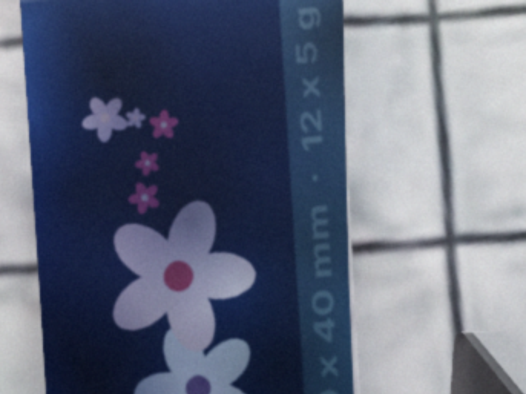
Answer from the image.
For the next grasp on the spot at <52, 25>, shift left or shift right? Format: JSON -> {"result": "left"}
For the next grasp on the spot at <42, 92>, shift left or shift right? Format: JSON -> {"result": "left"}
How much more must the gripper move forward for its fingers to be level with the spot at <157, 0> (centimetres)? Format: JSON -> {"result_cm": 1.2}
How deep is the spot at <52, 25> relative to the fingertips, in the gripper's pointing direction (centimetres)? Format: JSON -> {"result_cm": 1.0}
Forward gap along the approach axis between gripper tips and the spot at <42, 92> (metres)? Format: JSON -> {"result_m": 0.006}
